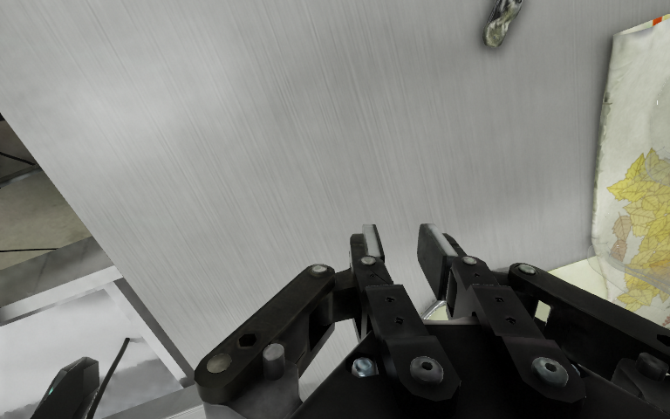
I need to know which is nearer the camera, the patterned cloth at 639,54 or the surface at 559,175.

patterned cloth at 639,54

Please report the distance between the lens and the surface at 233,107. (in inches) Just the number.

11.3

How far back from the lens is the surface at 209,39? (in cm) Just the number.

26.6

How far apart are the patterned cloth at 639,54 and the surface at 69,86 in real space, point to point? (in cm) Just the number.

49.4

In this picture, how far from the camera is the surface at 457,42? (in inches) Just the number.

11.4

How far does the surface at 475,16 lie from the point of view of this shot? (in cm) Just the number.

28.4

